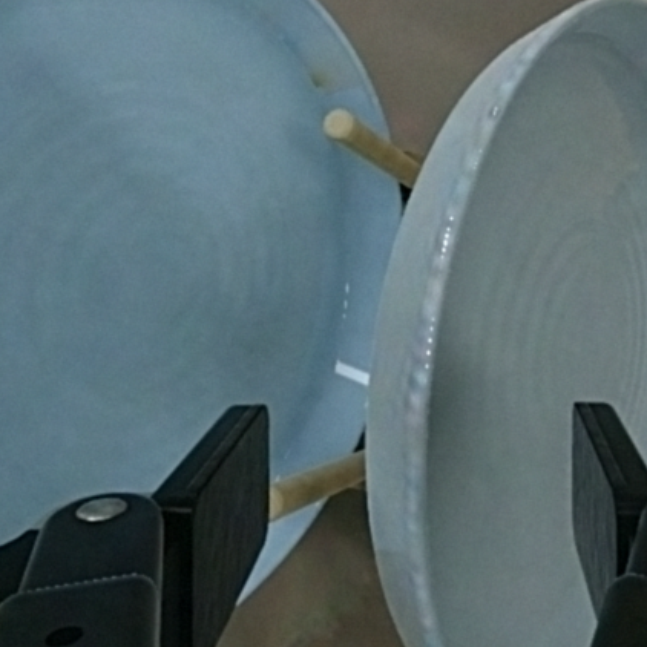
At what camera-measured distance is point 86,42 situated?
205mm

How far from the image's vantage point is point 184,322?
0.242 metres

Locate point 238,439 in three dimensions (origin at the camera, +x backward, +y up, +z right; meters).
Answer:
(-0.122, -0.015, -0.011)

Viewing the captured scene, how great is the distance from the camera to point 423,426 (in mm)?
140

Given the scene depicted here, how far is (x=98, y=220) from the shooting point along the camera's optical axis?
0.216 meters

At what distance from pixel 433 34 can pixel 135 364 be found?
19.5 cm

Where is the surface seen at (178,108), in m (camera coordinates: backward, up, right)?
(-0.228, 0.060, -0.039)

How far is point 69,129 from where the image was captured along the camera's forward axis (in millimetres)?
206

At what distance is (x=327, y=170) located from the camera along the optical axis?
0.278 meters

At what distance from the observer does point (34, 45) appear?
19.5 cm

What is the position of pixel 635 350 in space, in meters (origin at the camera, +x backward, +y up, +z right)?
(-0.241, -0.008, 0.094)

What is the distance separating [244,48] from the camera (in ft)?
0.792

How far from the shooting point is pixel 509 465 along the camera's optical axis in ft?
0.642

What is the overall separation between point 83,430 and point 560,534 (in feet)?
0.404
